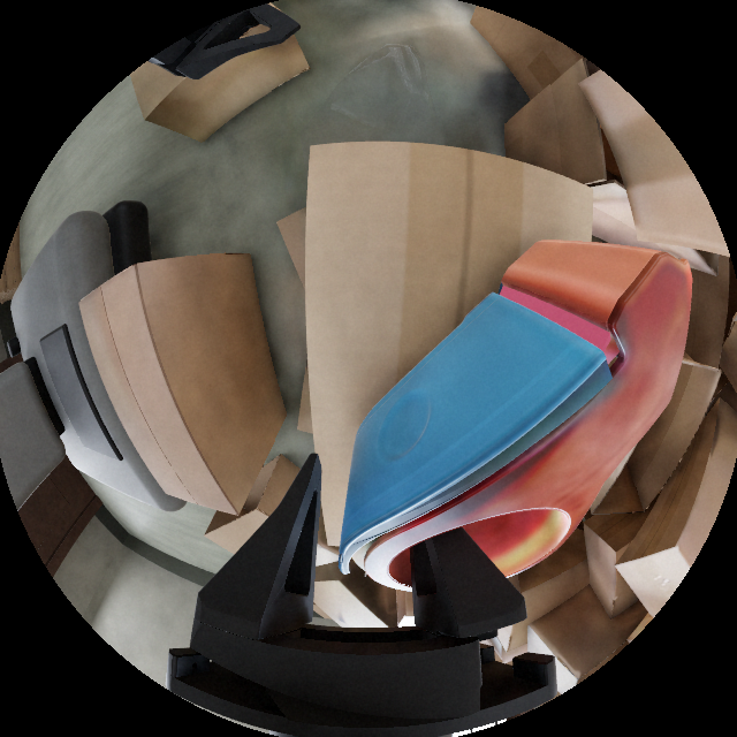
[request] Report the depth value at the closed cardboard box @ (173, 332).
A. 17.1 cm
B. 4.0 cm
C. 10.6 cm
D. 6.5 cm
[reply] A.
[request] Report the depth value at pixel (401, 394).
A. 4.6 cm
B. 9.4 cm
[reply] B.
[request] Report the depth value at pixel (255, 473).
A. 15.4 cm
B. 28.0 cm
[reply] B.
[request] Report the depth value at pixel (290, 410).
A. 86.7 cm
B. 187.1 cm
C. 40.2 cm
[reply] C.
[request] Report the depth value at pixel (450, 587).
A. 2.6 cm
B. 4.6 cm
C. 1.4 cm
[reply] B.
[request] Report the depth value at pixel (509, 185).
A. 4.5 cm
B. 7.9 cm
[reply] B.
